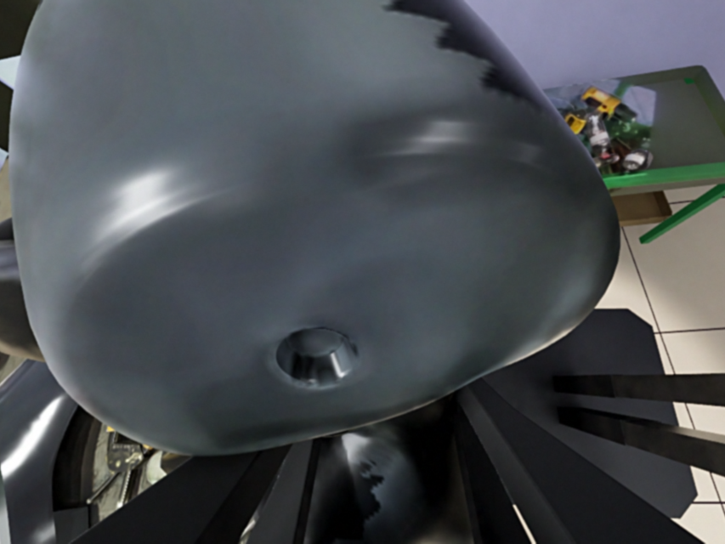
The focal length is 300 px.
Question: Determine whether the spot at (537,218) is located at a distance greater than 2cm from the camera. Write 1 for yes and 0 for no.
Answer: 1

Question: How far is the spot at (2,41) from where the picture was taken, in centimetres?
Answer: 76.8cm.

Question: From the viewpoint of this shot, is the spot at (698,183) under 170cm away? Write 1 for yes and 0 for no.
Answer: 1

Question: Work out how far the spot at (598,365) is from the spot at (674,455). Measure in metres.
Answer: 0.538m.

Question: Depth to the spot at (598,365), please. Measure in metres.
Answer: 0.949m.

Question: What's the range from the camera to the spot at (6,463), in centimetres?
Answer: 36.1cm.

